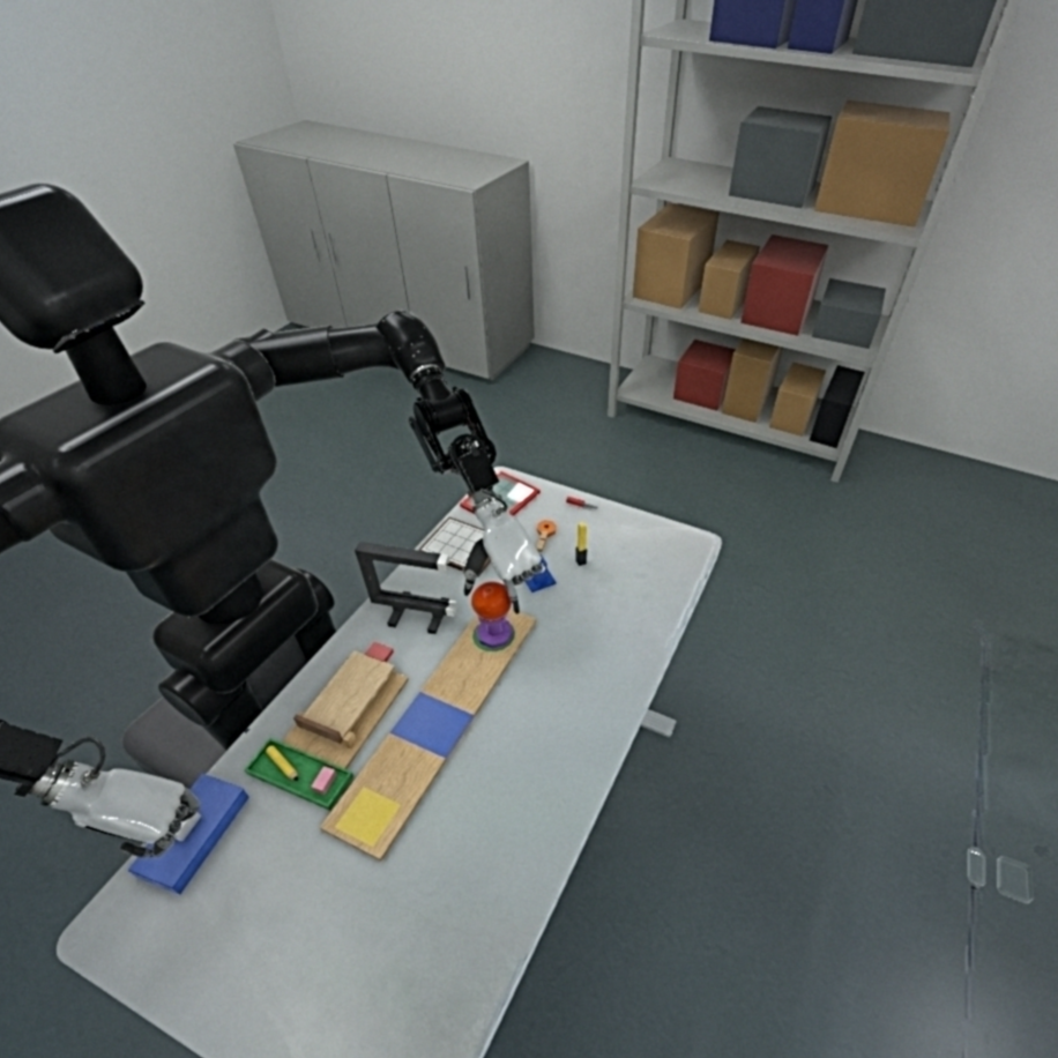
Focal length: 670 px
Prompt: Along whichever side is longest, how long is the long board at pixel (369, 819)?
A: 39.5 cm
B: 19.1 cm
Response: A

